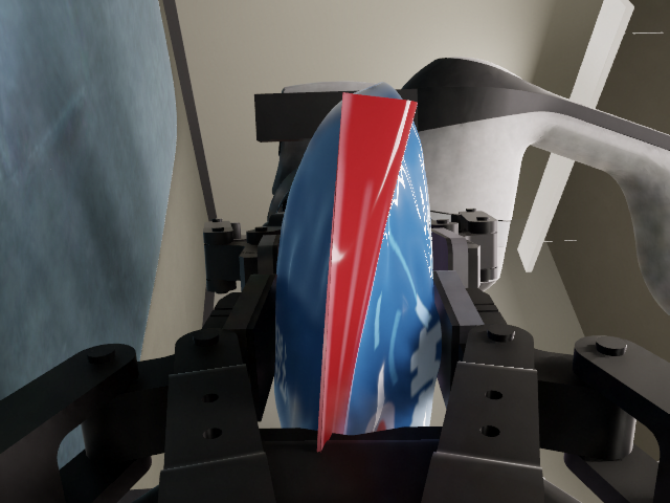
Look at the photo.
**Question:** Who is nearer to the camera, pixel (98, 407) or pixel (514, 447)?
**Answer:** pixel (514, 447)

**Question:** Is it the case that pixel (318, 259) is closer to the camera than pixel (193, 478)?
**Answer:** no

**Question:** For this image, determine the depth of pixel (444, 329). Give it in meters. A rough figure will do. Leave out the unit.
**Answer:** 0.13

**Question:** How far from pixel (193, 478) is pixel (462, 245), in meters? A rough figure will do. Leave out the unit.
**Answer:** 0.15

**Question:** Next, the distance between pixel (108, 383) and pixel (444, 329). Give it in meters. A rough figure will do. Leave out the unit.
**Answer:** 0.07

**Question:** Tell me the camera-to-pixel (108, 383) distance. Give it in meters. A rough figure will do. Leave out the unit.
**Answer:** 0.10

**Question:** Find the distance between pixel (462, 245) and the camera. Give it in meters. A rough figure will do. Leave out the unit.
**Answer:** 0.20

